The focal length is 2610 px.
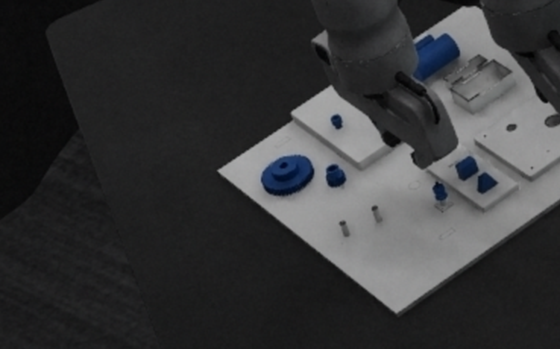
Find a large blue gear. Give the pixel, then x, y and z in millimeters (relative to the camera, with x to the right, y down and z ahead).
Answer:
[283, 184], at (4, 11, 3037)

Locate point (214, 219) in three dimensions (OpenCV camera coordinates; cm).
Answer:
(-7.6, 5.2, 305.3)

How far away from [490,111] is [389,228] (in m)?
0.208

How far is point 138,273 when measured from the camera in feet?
9.904

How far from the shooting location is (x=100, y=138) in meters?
3.243

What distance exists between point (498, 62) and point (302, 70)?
0.901ft

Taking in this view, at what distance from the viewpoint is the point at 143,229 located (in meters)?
3.079

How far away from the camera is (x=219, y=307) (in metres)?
2.930

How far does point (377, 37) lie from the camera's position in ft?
9.043

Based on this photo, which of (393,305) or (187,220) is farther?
(187,220)

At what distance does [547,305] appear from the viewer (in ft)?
9.085

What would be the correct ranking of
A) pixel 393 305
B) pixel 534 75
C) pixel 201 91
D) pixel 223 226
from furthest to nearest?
pixel 201 91, pixel 223 226, pixel 393 305, pixel 534 75

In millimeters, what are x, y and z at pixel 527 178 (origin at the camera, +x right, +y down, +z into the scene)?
(276, 4, 2923)

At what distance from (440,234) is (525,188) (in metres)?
0.109

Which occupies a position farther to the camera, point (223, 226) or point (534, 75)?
point (223, 226)

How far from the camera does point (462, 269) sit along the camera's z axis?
9.344ft

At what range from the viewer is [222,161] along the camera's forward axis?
10.276ft

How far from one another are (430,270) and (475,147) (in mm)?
202
